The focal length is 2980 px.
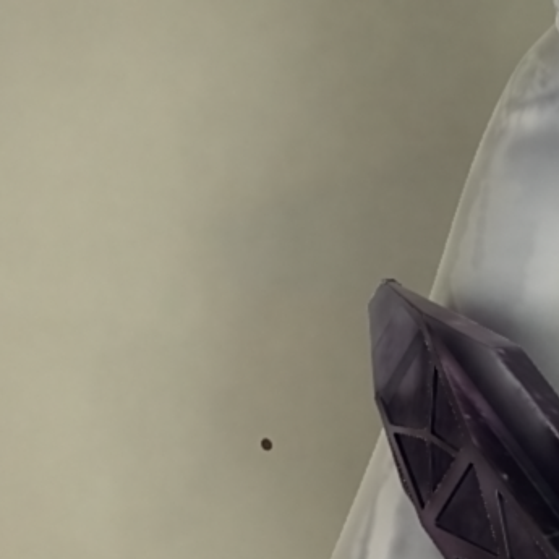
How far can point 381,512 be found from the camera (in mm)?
450

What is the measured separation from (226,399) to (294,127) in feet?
0.179

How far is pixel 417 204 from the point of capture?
1.869 ft

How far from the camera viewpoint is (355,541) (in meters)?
0.455

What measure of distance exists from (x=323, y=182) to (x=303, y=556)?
0.072 metres

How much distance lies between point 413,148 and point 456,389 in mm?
161

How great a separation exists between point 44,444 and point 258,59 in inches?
3.41

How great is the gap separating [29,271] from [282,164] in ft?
0.183

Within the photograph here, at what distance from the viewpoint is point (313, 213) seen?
22.66 inches

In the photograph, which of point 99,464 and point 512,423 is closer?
point 512,423

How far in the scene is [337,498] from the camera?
0.568m

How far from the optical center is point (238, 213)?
0.580 metres

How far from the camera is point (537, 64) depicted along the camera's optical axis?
1.410 ft

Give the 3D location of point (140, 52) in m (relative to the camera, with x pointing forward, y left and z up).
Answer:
(0.590, 0.028, 0.045)

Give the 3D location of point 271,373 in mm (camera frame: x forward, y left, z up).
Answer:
(574, 2, -18)

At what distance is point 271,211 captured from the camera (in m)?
0.578

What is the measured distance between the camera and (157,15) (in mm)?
590

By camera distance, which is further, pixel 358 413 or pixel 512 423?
pixel 358 413

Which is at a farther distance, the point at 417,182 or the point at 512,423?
the point at 417,182

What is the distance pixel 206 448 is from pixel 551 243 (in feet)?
0.550

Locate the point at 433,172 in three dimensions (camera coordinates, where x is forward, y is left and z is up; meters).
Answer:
(0.569, -0.029, 0.020)
